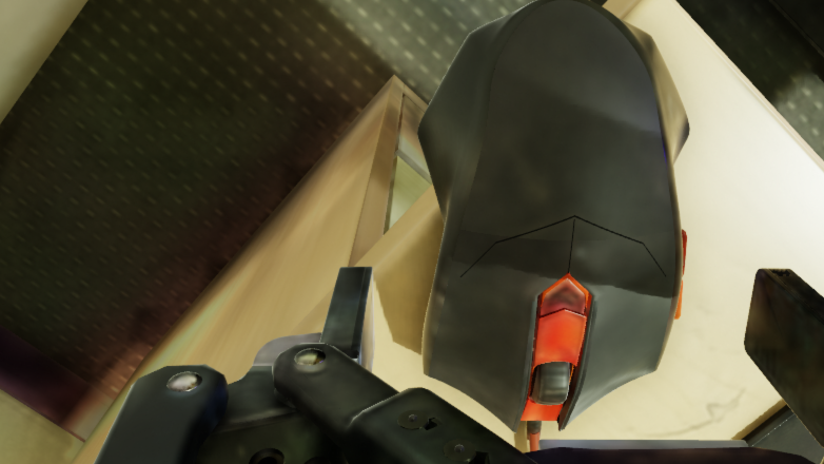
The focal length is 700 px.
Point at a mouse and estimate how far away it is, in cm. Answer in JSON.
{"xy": [525, 282], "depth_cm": 16.5}
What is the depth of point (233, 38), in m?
0.922
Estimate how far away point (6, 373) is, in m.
1.021
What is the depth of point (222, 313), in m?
0.638
